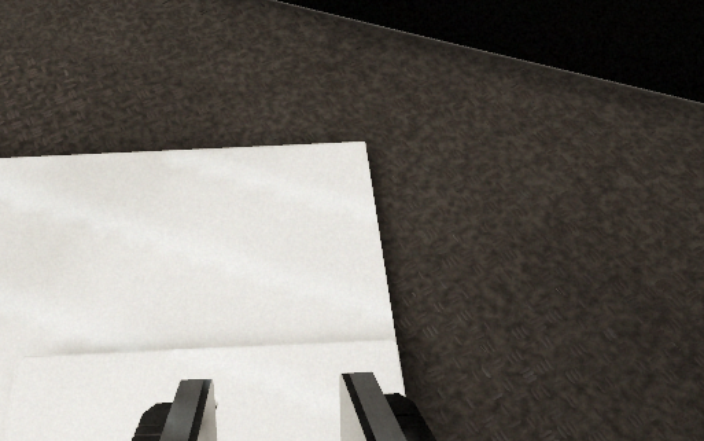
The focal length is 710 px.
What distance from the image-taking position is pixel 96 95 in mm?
368

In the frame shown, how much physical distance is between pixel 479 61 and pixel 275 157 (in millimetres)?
130

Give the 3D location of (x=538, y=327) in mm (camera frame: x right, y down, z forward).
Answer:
(77, 46, 315)

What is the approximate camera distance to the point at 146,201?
0.33 meters

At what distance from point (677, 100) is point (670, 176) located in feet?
0.17

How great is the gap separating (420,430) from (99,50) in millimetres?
326

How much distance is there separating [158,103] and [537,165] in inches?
7.66

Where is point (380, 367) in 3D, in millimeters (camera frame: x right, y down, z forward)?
(10, 57, 277)

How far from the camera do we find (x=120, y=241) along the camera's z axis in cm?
31.2

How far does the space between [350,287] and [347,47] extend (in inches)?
6.03

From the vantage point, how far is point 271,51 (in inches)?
15.52

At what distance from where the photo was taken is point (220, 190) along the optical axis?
33.3cm

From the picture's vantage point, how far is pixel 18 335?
282 millimetres

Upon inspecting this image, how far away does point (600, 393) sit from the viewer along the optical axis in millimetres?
301

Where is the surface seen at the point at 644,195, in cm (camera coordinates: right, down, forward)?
(13.5, -1.1, 35.9)

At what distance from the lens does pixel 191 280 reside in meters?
0.30

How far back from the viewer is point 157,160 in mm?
339
